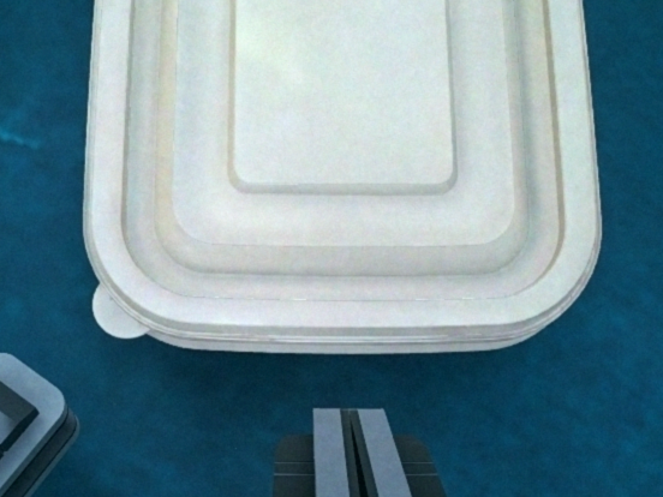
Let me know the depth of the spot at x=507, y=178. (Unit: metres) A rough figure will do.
0.21 m
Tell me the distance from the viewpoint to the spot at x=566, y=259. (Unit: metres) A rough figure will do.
0.20 m
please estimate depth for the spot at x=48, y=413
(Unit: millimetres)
176 mm
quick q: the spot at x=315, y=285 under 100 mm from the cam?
no
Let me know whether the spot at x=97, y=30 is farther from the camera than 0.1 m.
yes
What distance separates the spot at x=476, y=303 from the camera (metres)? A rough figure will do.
0.20 m
